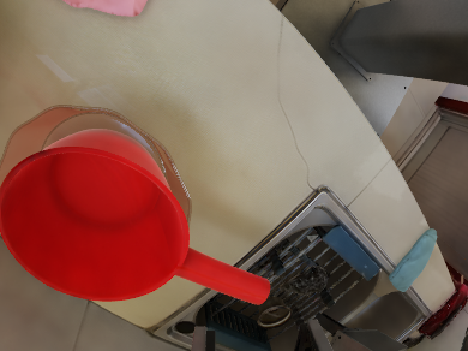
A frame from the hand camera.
fingertips to the drain rack at (353,254):
420 mm.
sideways offset of the red plastic ladle at (48,210) from fingertips:
Left: 208 mm.
pixel (136,6) left-right relation to gripper:
Left.
lateral gap from the gripper to pixel (196,265):
Left: 34 mm.
distance camera to the red plastic ladle at (48,210):
270 mm.
pixel (136,6) forward offset from the gripper tips along the gripper's axis:
214 mm.
pixel (196,265) depth along approach from the fingertips:
157 mm.
